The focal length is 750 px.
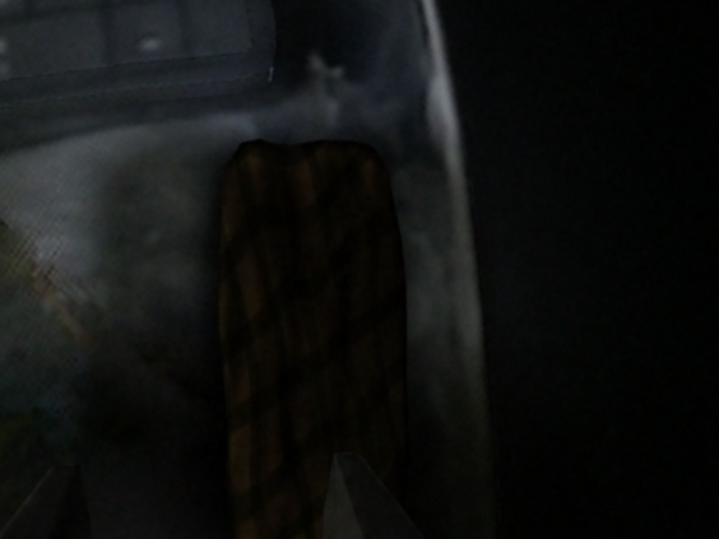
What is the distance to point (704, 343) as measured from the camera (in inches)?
4.39

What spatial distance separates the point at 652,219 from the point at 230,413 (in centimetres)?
11.0

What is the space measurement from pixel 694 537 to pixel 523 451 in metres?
0.074

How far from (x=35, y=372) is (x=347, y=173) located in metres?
0.097

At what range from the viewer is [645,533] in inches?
5.03

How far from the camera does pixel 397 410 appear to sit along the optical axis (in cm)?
18.8

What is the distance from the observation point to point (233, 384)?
18.1cm

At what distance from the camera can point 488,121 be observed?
193 millimetres

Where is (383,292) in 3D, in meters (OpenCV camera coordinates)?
(0.006, 0.006, 0.187)

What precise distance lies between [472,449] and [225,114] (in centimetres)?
11.3

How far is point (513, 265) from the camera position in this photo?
0.612 ft

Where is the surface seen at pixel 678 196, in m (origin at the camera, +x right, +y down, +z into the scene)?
(0.053, -0.013, 0.116)

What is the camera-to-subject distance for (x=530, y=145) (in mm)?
170

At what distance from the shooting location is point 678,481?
11.8 centimetres

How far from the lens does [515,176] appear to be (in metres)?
0.180

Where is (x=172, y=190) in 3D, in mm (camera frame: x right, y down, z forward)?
(-49, -21, 193)
